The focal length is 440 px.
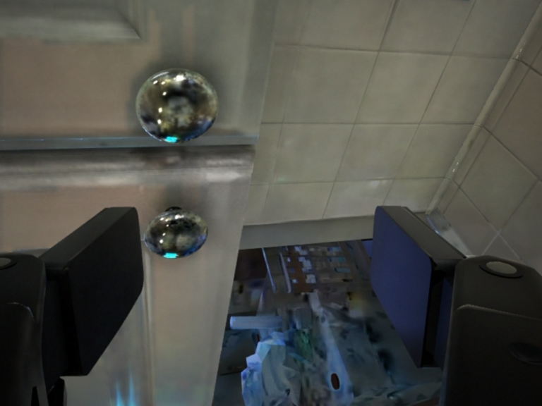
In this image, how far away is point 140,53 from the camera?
17.9 centimetres

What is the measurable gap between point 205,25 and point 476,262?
0.495ft

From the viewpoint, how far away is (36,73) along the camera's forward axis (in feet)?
0.571

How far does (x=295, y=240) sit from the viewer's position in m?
0.797

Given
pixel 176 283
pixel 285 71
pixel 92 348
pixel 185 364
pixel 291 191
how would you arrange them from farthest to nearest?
pixel 291 191
pixel 285 71
pixel 185 364
pixel 176 283
pixel 92 348

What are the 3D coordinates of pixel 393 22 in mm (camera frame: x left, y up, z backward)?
(-153, 227, -545)

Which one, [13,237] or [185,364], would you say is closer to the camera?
[13,237]

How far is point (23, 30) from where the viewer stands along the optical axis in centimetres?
16.3

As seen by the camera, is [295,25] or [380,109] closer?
[295,25]

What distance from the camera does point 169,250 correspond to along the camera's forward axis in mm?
230

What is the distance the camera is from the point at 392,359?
162.5cm

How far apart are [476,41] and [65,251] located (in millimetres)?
652

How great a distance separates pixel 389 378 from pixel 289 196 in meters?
1.157

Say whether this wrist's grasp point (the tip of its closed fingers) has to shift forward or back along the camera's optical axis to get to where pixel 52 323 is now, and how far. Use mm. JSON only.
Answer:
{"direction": "back", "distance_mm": 44}

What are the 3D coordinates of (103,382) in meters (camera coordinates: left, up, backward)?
(0.136, -0.146, -0.354)

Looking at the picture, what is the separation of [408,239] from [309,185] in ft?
2.050

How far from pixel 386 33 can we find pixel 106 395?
509 millimetres

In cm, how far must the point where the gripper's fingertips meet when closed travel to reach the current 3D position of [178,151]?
12.7

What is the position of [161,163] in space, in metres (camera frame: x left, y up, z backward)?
(0.056, 0.020, -0.225)

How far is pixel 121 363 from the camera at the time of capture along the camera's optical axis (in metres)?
0.350

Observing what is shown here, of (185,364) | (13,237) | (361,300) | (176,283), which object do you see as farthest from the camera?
(361,300)

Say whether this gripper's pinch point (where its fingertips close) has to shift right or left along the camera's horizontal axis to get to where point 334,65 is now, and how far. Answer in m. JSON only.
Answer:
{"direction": "right", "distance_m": 0.085}

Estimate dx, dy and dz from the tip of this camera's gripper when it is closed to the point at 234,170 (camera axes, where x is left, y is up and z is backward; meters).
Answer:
(0.017, 0.027, -0.124)

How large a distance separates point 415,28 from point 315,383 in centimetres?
168.4

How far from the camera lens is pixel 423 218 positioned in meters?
0.849

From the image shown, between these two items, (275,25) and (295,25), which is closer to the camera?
(275,25)

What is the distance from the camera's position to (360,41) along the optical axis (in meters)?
0.552
